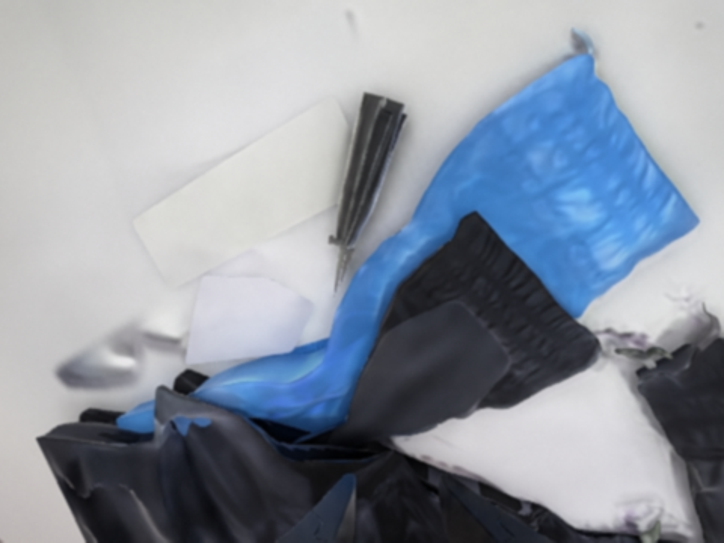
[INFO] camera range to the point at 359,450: 244 mm.
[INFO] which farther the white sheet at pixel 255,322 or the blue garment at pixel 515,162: The white sheet.
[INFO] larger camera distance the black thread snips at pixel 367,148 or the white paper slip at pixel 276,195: The white paper slip.
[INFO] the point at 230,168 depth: 226 mm.
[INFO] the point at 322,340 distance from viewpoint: 247 mm.
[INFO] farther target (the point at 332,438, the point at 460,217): The point at 332,438.
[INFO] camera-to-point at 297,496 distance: 217 mm.
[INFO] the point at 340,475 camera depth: 220 mm.
